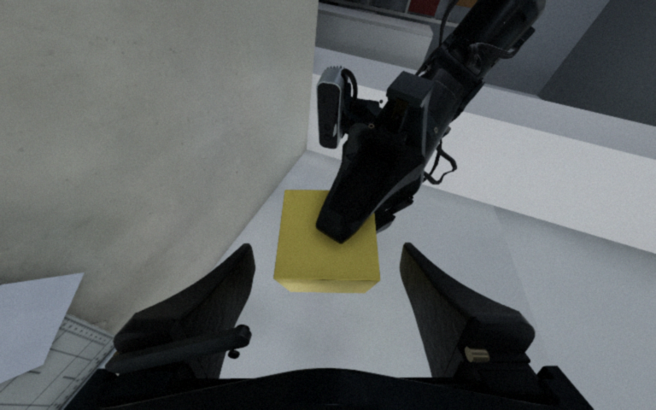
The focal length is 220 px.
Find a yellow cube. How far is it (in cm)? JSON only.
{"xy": [302, 265], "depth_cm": 12.4}
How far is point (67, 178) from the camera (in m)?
0.247
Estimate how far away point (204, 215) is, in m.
0.496
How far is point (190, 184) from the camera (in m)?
0.425
